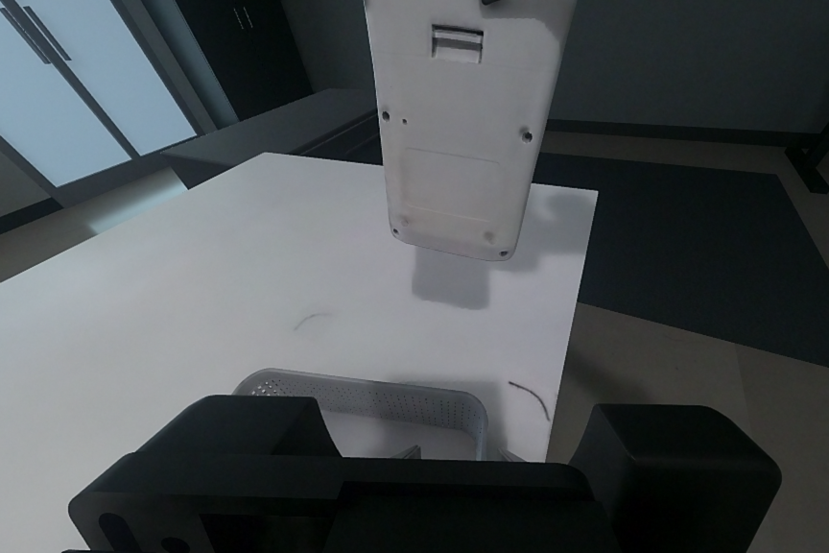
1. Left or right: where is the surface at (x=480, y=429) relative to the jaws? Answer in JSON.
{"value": "right"}
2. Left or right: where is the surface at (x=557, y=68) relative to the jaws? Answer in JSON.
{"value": "right"}
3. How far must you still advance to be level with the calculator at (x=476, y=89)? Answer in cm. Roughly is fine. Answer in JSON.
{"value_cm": 5}
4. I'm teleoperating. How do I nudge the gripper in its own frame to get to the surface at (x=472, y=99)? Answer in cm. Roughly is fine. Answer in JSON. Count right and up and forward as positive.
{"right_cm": 0, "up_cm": 16, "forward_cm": 5}
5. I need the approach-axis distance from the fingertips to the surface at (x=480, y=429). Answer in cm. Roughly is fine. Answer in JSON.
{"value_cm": 5}
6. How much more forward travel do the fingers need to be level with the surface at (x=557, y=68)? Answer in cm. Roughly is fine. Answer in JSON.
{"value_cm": 5}
